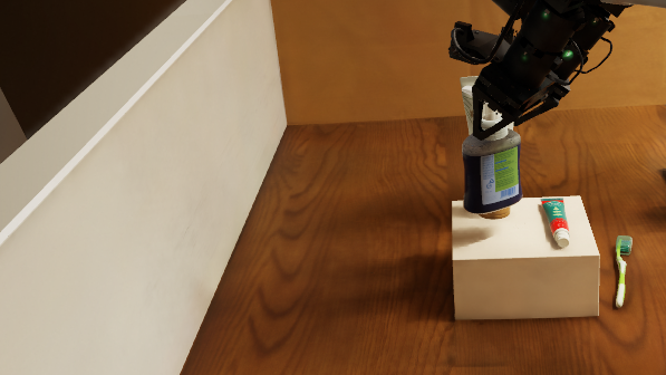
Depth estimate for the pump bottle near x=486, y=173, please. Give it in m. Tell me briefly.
Its depth is about 1.17 m.
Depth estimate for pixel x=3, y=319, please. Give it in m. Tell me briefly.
About 0.75 m.
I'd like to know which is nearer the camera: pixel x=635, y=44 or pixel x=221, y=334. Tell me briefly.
Pixel x=221, y=334 is nearer.
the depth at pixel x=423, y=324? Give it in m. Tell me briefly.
I'd estimate 1.23 m.
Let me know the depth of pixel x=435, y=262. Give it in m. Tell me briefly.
It's roughly 1.38 m from the lens.
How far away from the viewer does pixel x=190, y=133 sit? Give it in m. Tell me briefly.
Depth: 1.29 m.
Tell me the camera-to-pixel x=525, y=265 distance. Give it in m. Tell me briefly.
1.18 m from the camera.
